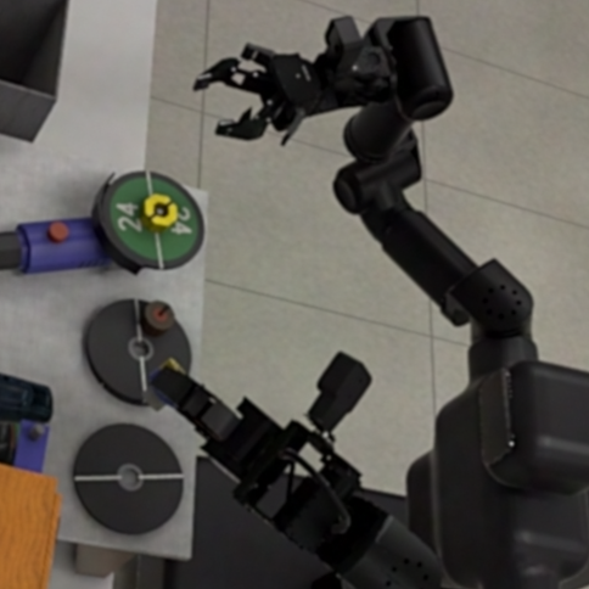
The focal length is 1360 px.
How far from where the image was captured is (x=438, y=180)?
3479 mm

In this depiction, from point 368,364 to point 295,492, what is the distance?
1.766m

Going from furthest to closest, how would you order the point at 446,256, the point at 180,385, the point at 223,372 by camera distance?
the point at 223,372, the point at 446,256, the point at 180,385

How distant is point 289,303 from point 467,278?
1.212m

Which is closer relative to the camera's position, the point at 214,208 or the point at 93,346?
the point at 93,346

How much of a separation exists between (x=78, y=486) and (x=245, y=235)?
62.03 inches

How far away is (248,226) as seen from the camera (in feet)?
10.280

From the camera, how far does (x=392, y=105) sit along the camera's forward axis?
6.069 feet

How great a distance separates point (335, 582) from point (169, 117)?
1.248 m

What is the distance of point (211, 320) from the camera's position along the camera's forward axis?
2972 mm

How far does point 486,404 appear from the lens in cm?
170.5

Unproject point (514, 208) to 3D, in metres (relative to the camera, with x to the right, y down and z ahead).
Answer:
(0.573, -0.224, 3.560)

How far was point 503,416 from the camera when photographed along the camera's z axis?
1660 mm

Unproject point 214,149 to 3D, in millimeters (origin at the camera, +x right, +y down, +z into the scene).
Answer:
(-187, -342, 3188)

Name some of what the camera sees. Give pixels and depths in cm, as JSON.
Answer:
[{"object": "brown cylinder", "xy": [153, 321], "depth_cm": 169.8}, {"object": "black disc", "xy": [153, 464], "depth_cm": 164.9}, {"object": "nut", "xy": [166, 223], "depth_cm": 169.1}, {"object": "green disc", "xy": [130, 233], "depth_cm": 168.9}]

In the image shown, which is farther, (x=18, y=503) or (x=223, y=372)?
(x=223, y=372)

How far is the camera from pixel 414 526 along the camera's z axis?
1940 mm

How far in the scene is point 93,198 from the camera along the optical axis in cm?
178.6
